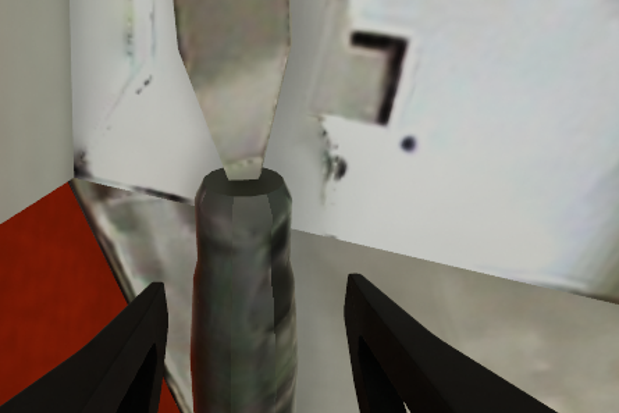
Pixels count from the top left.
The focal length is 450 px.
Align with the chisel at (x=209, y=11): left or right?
left
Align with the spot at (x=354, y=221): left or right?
right
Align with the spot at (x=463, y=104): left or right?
right
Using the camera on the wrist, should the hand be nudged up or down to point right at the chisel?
up
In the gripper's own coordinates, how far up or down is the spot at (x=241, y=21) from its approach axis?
up: 2.5 inches
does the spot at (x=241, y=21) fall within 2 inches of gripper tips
nope
